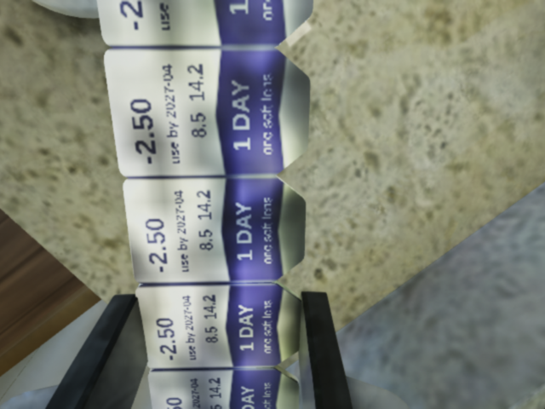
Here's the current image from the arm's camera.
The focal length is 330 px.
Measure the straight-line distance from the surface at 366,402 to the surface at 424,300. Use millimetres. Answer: about 117 millimeters
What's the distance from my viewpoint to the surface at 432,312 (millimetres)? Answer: about 159 millimeters
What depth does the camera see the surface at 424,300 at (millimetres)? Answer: about 167 millimeters
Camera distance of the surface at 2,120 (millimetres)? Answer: about 132 millimeters
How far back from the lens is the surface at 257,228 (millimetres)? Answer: about 82 millimeters
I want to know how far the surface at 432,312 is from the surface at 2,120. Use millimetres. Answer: about 203 millimeters
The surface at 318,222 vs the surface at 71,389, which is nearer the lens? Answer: the surface at 71,389
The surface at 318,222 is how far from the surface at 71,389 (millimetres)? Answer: about 123 millimeters
